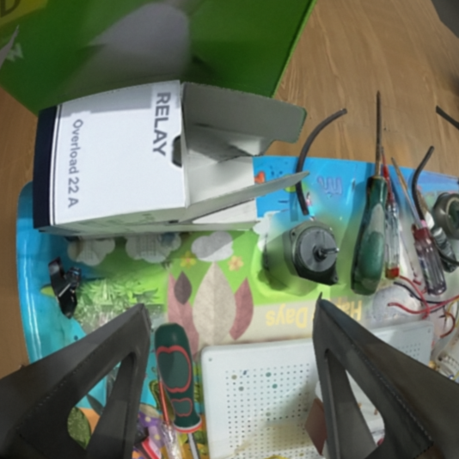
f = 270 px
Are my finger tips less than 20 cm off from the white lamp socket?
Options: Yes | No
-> No
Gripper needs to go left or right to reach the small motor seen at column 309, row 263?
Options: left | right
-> right
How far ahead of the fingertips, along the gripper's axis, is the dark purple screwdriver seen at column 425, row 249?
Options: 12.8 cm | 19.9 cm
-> 12.8 cm
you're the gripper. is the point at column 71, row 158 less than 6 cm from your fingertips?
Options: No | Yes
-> No
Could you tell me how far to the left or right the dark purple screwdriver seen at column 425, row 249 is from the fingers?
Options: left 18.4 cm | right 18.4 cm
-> right 18.4 cm
